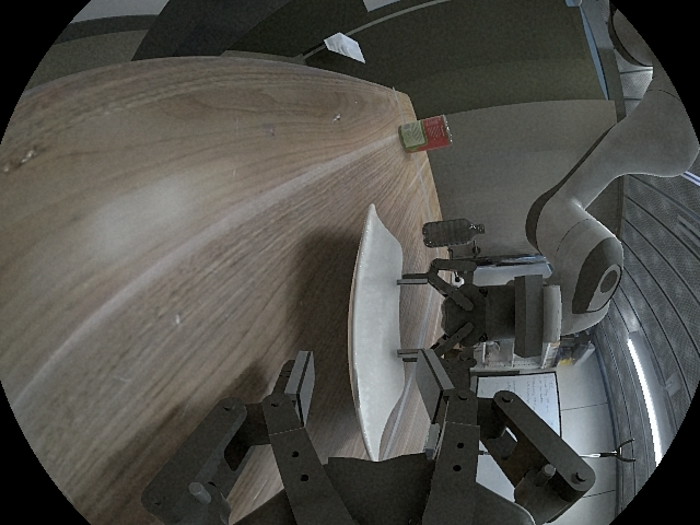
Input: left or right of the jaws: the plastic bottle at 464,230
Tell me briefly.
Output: Right, that's it.
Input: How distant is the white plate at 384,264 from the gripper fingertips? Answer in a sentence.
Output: It's 177 mm.
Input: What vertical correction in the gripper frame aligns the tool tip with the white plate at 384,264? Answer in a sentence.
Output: Move the gripper 18 mm up.
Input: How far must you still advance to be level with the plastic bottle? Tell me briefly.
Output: About 372 mm, forward only.
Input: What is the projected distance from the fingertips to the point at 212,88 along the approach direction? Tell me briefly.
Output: Around 23 mm to go.
